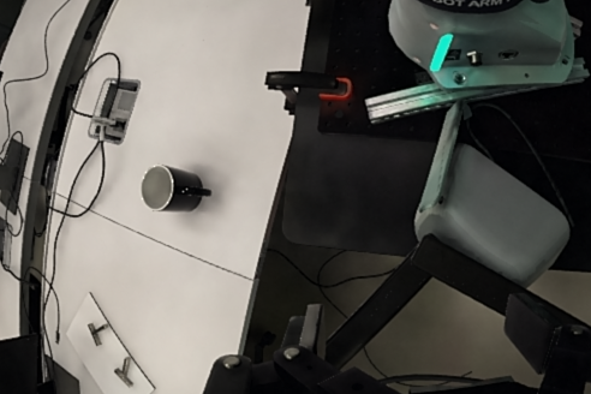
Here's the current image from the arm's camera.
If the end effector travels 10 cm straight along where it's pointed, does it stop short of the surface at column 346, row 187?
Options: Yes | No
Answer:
Yes
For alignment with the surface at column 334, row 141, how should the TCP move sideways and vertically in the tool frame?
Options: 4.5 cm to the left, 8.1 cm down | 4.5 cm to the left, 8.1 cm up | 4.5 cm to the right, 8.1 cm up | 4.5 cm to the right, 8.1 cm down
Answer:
4.5 cm to the left, 8.1 cm up
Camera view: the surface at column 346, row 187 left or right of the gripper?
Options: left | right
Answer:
left
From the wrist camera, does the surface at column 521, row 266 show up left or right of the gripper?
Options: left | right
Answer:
right
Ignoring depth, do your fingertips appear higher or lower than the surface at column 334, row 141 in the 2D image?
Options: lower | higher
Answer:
lower
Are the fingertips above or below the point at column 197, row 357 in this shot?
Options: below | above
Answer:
above
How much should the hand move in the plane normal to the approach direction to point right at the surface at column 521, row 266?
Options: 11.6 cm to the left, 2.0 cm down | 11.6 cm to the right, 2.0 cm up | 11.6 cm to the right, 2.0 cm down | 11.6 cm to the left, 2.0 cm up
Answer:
11.6 cm to the right, 2.0 cm down
